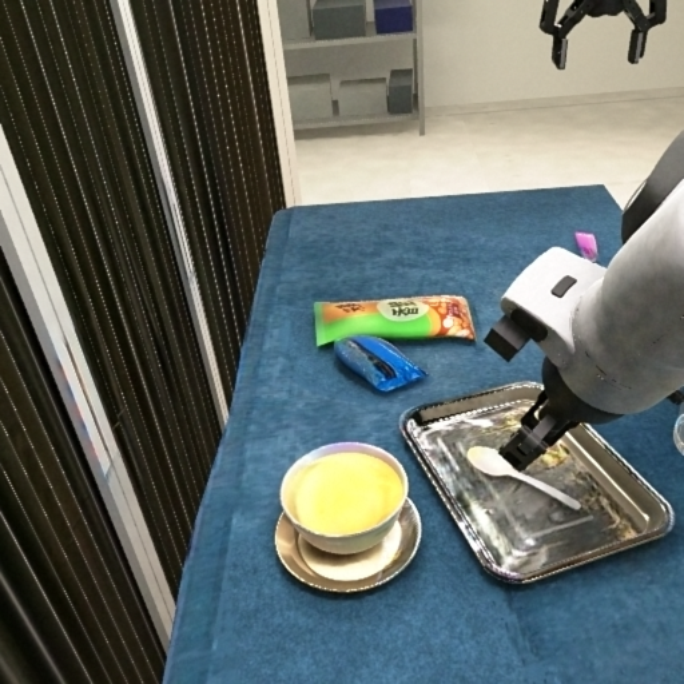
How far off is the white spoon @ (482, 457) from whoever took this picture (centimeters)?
75.7
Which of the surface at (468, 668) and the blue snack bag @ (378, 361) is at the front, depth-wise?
surface at (468, 668)
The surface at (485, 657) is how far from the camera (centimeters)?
57.4
